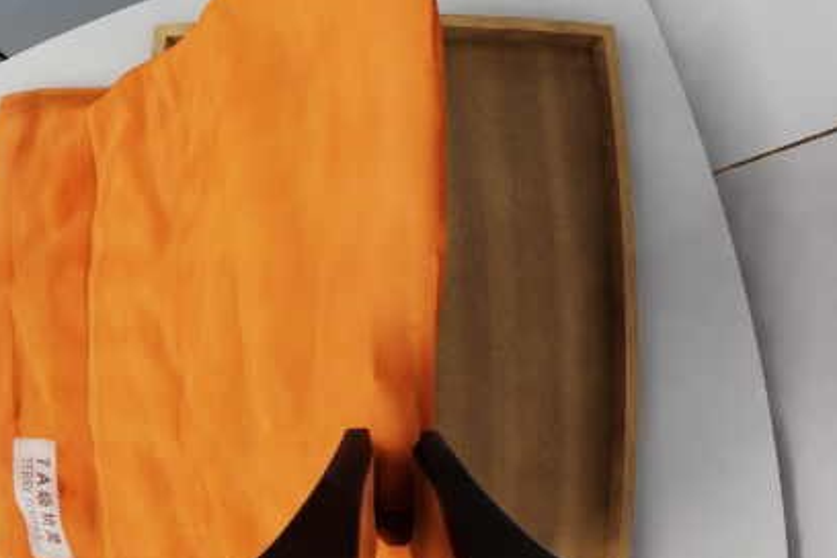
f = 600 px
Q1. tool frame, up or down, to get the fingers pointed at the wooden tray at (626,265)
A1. down

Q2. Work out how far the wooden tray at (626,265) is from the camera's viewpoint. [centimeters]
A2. 31.8 centimeters

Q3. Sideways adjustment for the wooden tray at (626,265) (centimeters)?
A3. right 13.7 centimeters

